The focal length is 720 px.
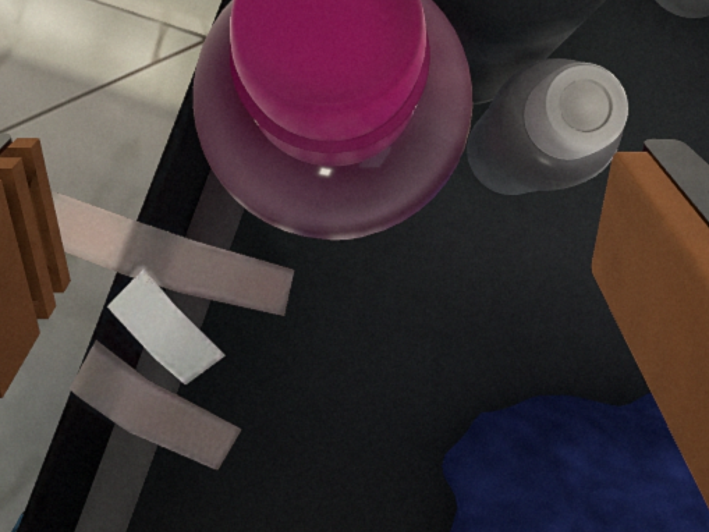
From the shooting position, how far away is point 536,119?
0.17 m

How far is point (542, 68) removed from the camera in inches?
7.02

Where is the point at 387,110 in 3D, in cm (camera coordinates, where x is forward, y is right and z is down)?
(9.2, 0.4, -2.1)

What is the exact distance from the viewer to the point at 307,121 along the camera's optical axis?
0.294ft

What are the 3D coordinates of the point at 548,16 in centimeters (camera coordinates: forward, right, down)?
(15.3, 4.3, -5.6)

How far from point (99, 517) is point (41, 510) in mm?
24

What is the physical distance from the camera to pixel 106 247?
0.17 metres

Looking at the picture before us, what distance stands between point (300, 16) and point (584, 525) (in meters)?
0.18

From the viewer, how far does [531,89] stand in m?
0.18

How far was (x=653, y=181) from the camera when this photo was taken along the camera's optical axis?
0.201 ft

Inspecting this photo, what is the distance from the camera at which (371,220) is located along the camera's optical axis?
0.421ft

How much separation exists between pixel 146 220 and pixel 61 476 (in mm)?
61

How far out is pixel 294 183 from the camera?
123mm

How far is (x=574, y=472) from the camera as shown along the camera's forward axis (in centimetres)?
22.0

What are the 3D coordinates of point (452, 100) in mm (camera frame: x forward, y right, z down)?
(124, 17, -30)
